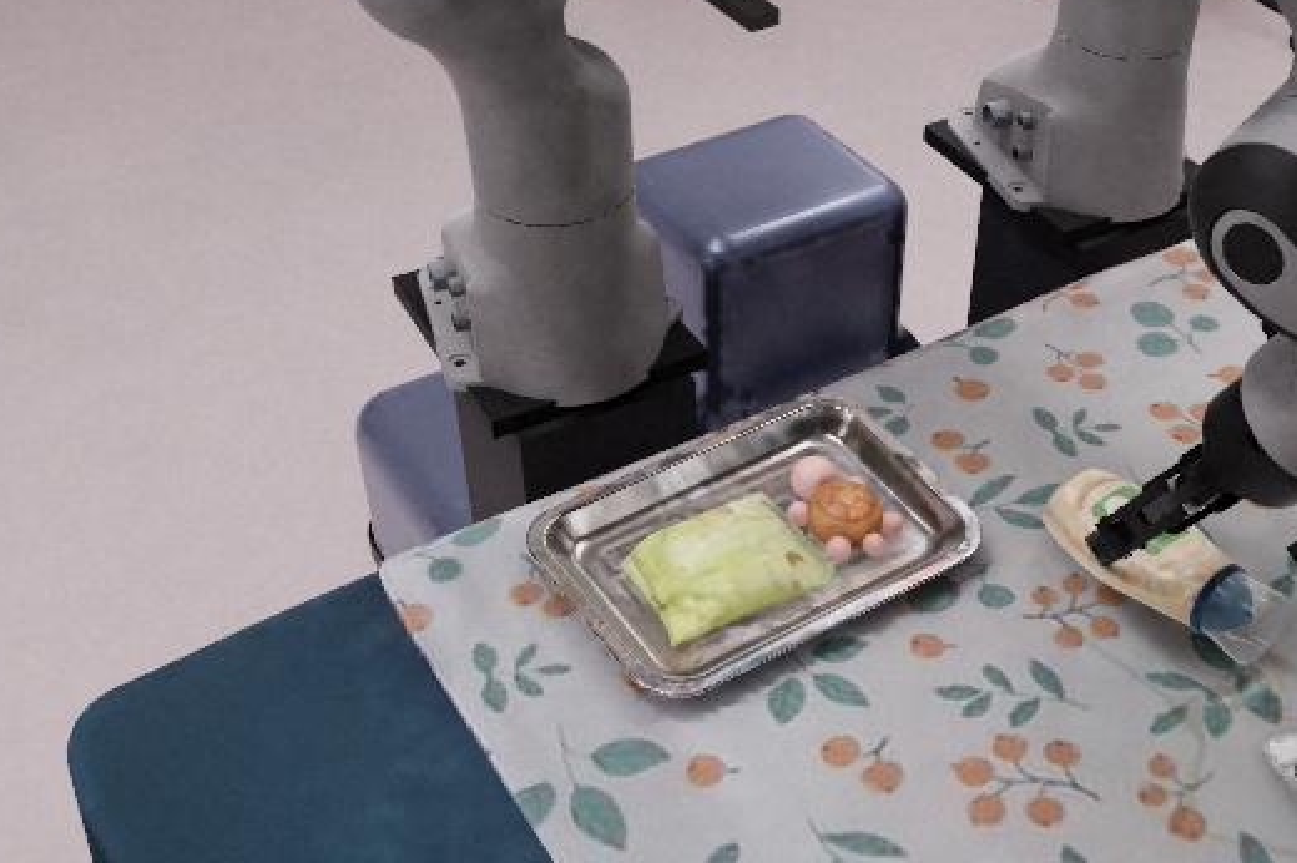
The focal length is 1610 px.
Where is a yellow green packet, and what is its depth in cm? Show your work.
Position in the image: (714, 582)
Edges: (646, 596), (804, 533)
Apparent size = sqrt((804 - 646)^2 + (596 - 533)^2) = 170 px
Real size: about 11.3 cm
Depth = focal length * real size / apparent size = 1610 * 11.3 / 170 = 107.0 cm
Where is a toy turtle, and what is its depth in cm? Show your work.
Position in the image: (831, 520)
Edges: (793, 469), (882, 553)
Apparent size = sqrt((882 - 793)^2 + (553 - 469)^2) = 122 px
Real size: about 8.4 cm
Depth = focal length * real size / apparent size = 1610 * 8.4 / 122 = 110.9 cm
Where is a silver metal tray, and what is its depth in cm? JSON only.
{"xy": [826, 425], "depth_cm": 112.6}
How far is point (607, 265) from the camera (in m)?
1.099
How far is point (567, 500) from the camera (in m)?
1.076
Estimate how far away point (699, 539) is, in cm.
102.7
